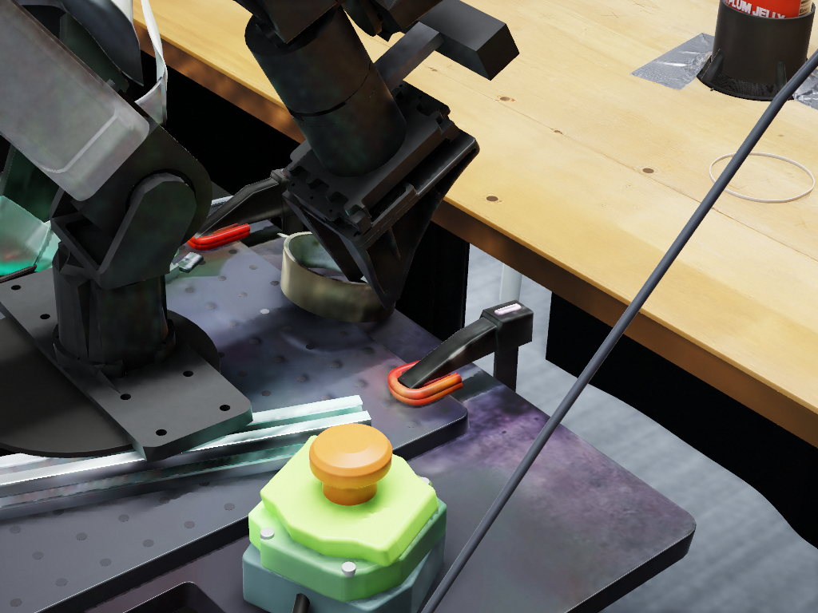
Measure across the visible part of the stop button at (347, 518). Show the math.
Actual size ≈ 10.1 cm
Edge pixels: (248, 518), (446, 518)
Apparent size = 446 - 248 = 198 px
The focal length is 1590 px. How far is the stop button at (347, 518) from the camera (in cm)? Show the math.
Distance = focal length × actual size / apparent size = 1590 × 10.1 / 198 = 81.1 cm
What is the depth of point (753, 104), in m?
1.319
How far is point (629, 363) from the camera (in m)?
2.388
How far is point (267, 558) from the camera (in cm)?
79.3
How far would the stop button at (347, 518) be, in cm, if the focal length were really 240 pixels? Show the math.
Distance = focal length × actual size / apparent size = 240 × 10.1 / 198 = 12.2 cm
